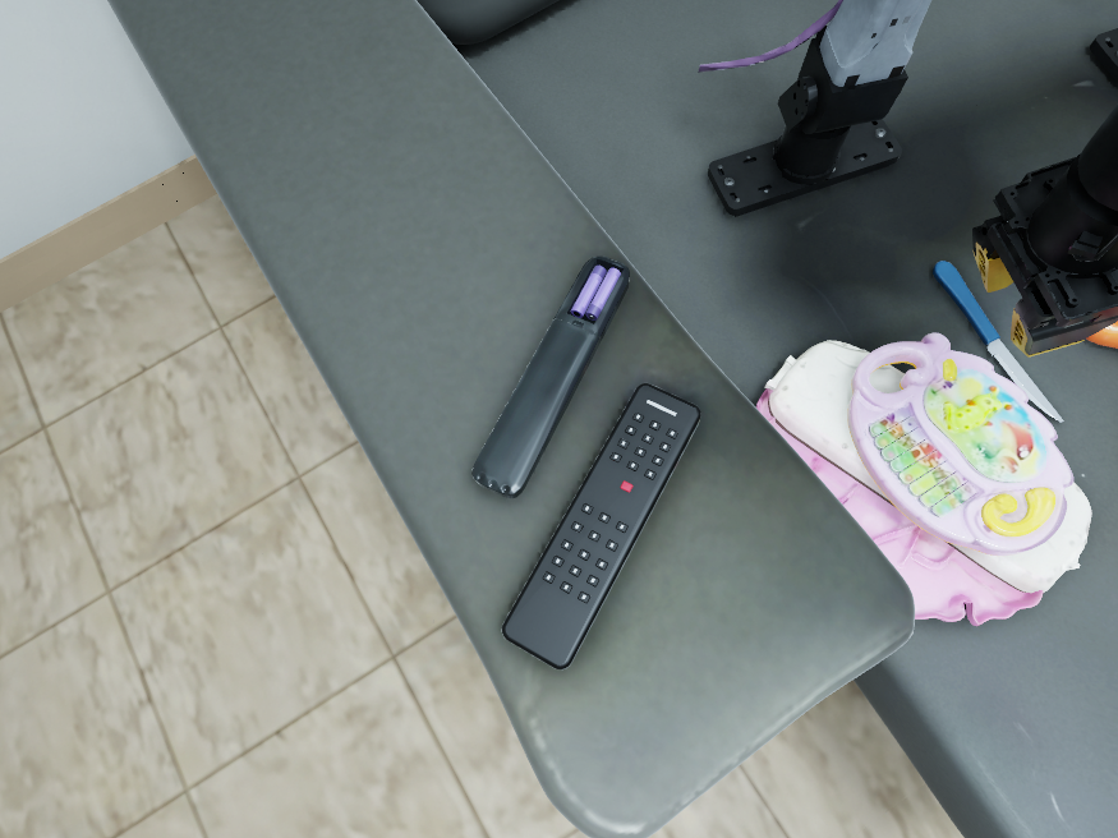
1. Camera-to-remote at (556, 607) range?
405mm.
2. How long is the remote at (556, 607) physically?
199mm.
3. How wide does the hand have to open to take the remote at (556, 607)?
50mm.
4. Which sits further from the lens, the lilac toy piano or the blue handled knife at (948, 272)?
The blue handled knife.
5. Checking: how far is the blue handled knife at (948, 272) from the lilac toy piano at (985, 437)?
210mm.
